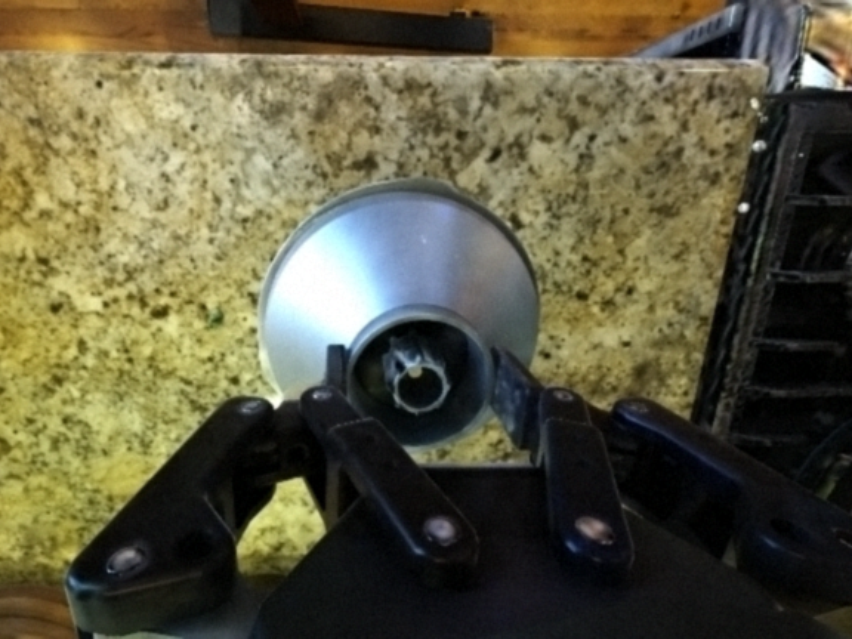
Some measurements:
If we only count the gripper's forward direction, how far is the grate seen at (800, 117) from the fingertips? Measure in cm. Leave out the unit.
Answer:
16.9
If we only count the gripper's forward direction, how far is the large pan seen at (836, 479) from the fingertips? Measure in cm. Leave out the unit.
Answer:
5.4
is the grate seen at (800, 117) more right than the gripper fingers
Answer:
yes
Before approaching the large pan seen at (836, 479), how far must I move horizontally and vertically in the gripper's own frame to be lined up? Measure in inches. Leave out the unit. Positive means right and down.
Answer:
11.1, 4.5
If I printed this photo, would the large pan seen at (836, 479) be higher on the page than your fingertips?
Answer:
no
